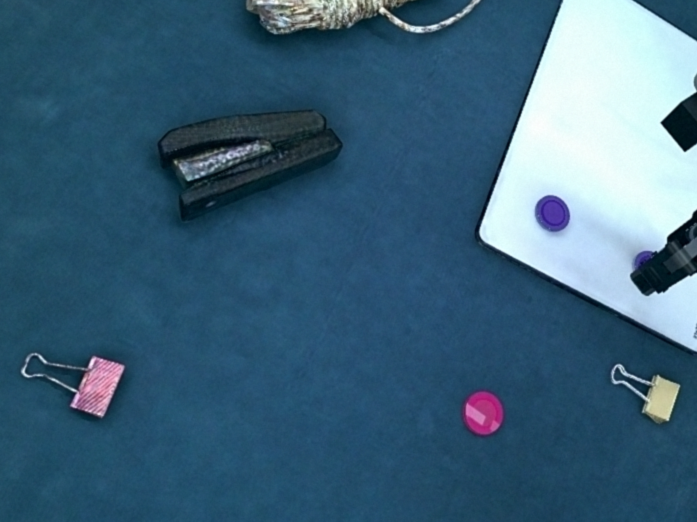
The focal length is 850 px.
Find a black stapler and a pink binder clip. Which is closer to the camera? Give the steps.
Black stapler: pixel (267, 152), depth ≈ 58.8 cm
Pink binder clip: pixel (103, 380), depth ≈ 51.6 cm
Compare the depths: 51.6 < 58.8
Answer: pink binder clip
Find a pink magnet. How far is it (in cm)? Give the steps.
Location: (482, 419)
Edges: (483, 392), (483, 435)
Span in the image = 435 − 392 = 43 px
Physical span ≈ 3.1 cm
Distance from the camera = focal length × physical span / span in the image = 850 × 3.1 / 43 = 61.3 cm
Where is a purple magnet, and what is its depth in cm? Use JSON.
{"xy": [558, 211], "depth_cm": 68.6}
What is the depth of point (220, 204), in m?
0.579
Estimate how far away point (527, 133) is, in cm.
70.5
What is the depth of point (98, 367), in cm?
51.8
